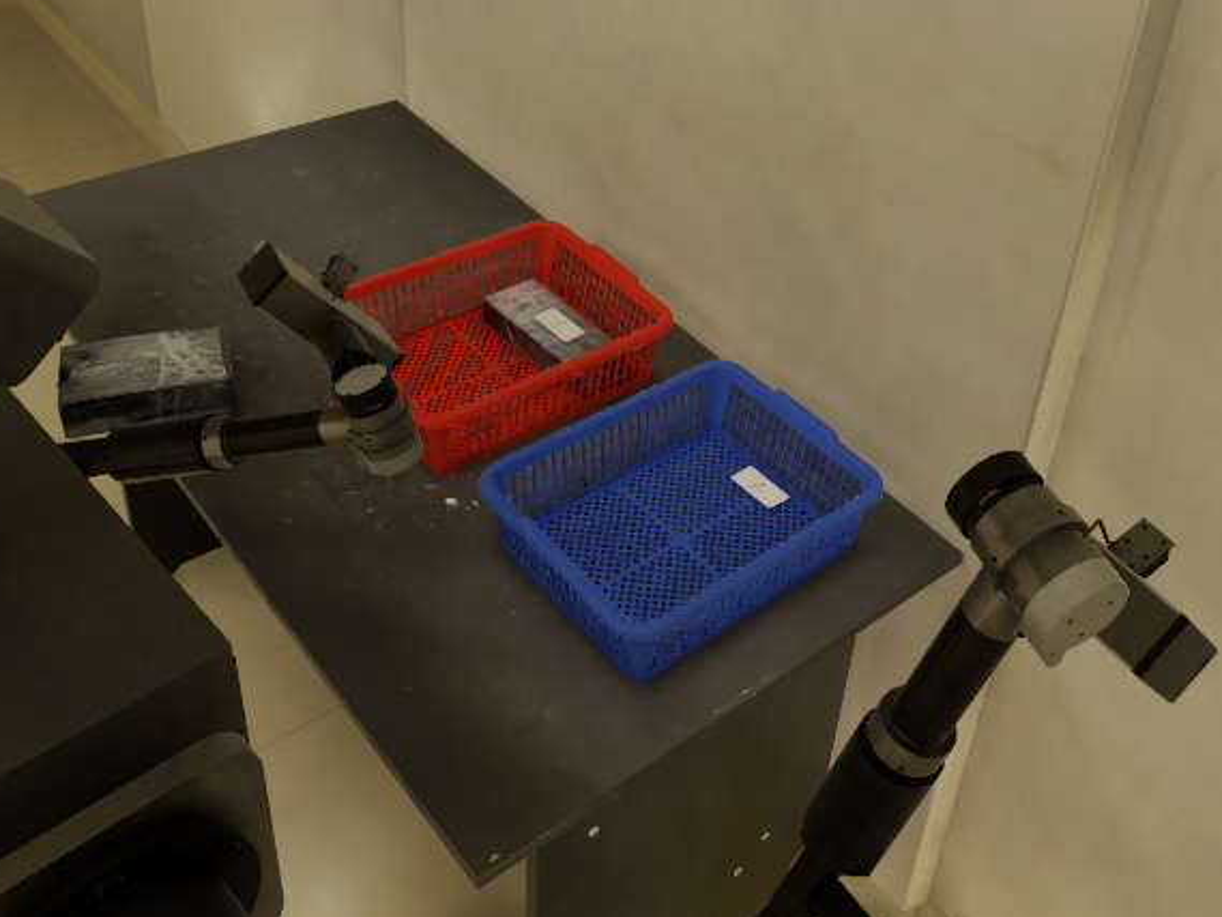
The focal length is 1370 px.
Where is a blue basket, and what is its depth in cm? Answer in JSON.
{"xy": [819, 432], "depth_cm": 146.6}
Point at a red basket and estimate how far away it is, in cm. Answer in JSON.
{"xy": [546, 233], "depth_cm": 174.8}
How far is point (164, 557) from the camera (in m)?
2.213
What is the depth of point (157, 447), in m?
1.238
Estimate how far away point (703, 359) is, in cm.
170.7
